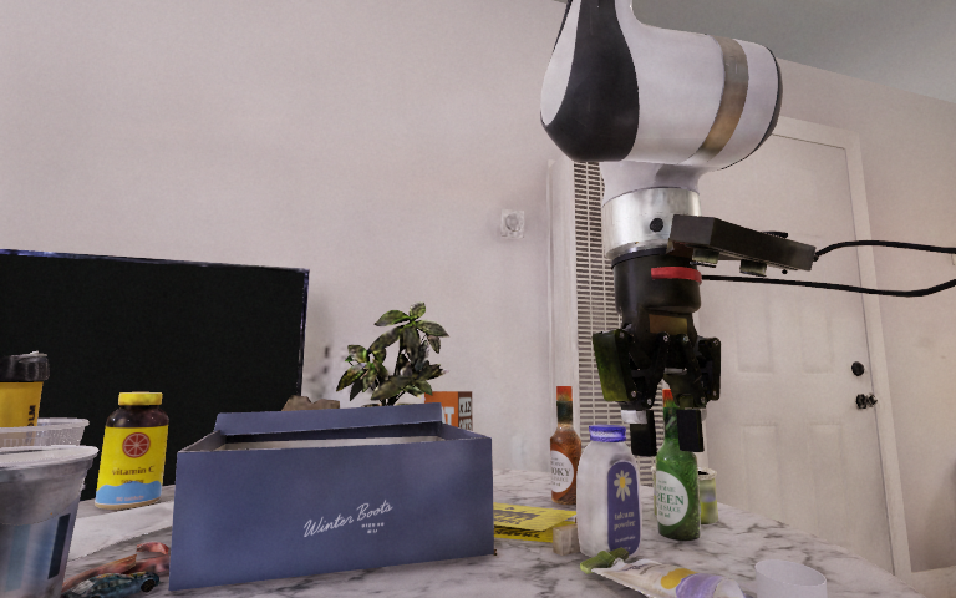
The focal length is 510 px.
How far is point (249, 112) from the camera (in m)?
1.615
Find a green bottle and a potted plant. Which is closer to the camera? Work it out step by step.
Green bottle: pixel (682, 520), depth ≈ 59.7 cm
Potted plant: pixel (400, 381), depth ≈ 125.6 cm
Depths: 59.7 < 125.6
Answer: green bottle
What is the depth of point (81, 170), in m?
1.448
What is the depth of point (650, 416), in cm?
41.8
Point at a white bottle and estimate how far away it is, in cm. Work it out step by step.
Position in the image: (609, 493)
Edge pixels: (576, 499), (641, 499)
Apparent size = 641 − 576 = 65 px
Real size ≈ 7.0 cm
Distance from the camera = focal length × real size / apparent size = 510 × 7.0 / 65 = 54.9 cm
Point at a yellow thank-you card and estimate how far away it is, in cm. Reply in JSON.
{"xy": [502, 515], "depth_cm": 67.9}
